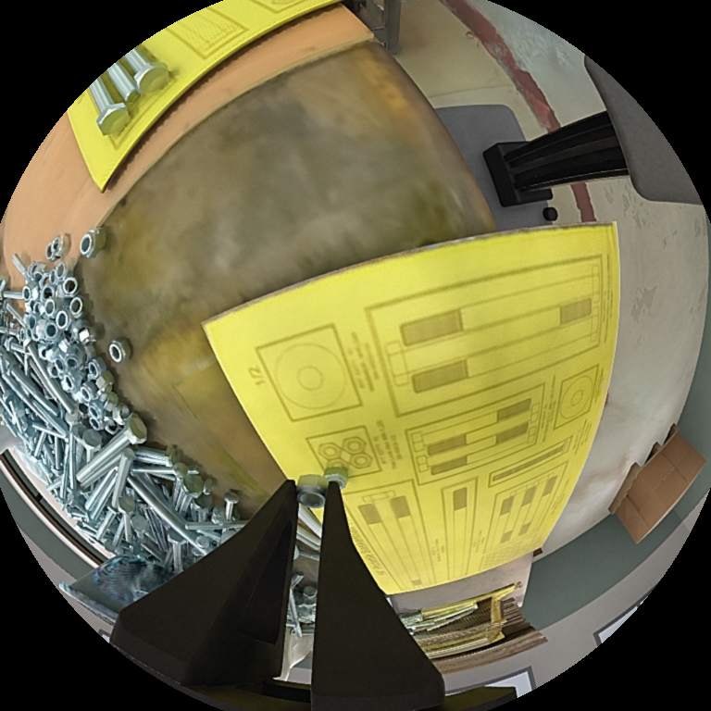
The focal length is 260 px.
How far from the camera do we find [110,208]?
79 mm

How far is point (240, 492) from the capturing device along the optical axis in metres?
0.158

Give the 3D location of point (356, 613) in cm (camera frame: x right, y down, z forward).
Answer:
(0.0, 4.7, 3.1)

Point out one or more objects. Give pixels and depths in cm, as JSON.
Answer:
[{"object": "yellow template card", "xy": [458, 428], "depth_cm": 12.4}]

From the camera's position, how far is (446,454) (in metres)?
0.131

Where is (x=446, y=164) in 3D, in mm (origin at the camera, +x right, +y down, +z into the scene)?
(38, -80, 84)

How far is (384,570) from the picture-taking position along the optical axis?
200 mm

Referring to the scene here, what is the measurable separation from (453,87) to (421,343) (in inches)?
41.44

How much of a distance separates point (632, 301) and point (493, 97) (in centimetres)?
121.1

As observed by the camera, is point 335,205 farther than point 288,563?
Yes

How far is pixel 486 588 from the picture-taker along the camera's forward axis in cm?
31.4

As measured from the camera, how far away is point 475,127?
0.432 metres

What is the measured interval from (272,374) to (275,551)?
72mm

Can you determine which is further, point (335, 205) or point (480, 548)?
point (480, 548)

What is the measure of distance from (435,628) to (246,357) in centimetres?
65.3

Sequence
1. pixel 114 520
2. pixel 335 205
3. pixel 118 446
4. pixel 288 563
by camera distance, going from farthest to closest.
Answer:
pixel 114 520 > pixel 118 446 > pixel 335 205 > pixel 288 563

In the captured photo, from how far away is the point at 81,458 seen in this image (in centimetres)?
11.6

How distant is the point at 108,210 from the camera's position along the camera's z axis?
3.10 inches
